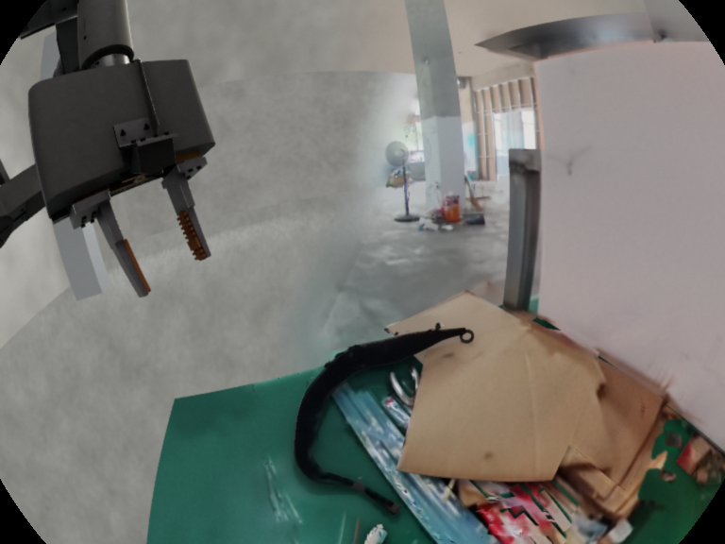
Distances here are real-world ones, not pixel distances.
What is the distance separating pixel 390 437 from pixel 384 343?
135mm

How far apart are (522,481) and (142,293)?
0.347 meters

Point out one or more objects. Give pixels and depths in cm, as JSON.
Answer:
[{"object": "long black curved band", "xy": [306, 460], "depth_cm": 24.0}, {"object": "long blue strips", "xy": [469, 525], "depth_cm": 16.5}, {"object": "flat cardboard sheet", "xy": [507, 389], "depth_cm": 30.2}, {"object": "steel ring", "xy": [395, 382], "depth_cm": 34.8}]

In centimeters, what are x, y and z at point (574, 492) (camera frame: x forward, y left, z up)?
(16.1, -20.1, -20.9)

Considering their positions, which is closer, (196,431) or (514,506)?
(514,506)

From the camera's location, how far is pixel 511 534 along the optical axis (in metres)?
0.142

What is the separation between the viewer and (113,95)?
11.2cm

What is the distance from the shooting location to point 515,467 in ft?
0.675

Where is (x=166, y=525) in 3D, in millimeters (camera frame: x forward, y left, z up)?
(159, 198, -256)

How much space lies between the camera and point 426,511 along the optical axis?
0.615ft

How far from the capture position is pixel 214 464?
24.5 cm

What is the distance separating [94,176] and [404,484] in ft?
1.116

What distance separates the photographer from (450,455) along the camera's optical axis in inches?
9.29

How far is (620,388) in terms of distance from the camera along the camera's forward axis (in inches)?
9.76

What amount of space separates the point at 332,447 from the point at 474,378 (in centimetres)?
19.2

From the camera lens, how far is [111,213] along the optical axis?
0.418 feet
